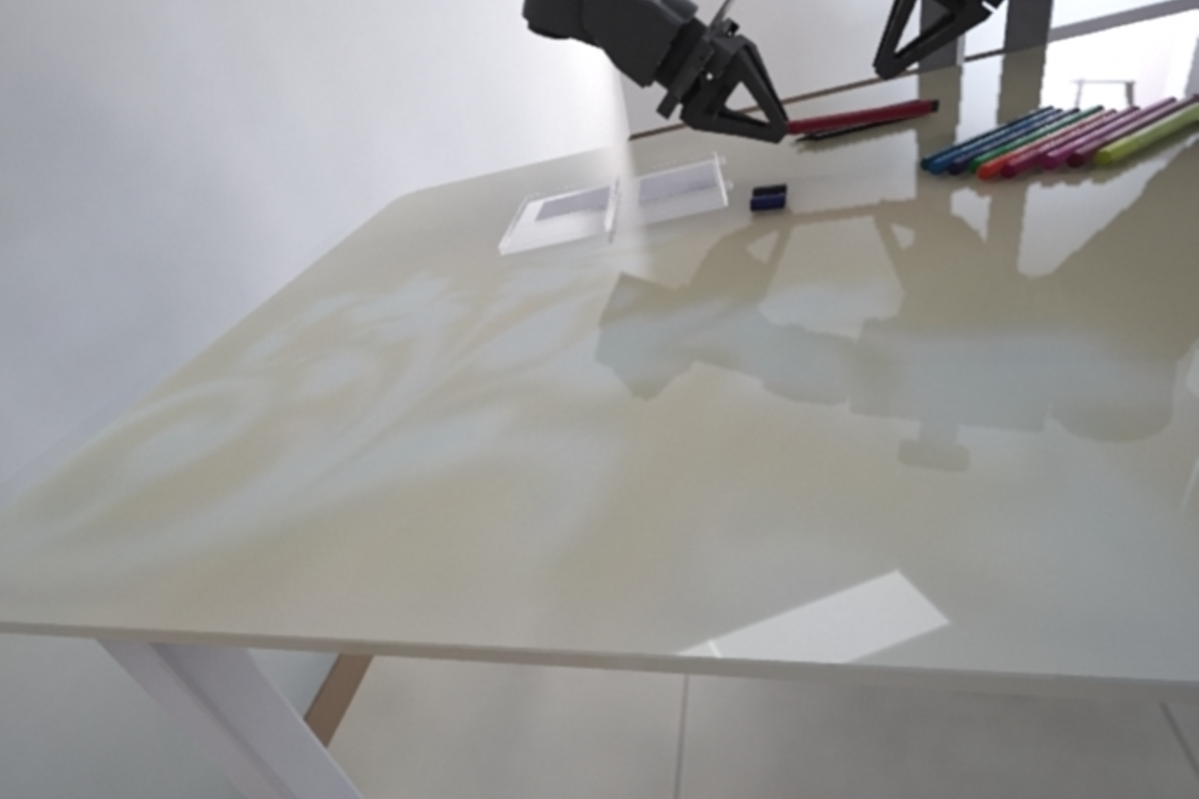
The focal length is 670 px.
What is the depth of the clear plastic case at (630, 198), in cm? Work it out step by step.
True size ≈ 21.4 cm
Opposite edges: (510, 225), (722, 178)
Size in pixels = √((722 - 510)² + (225 - 178)²) = 217 px
Distance from the camera = focal length × true size / size in pixels = 670 × 21.4 / 217 = 66.1 cm
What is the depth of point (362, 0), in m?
1.417
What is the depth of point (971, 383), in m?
0.300
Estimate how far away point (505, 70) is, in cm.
217.5
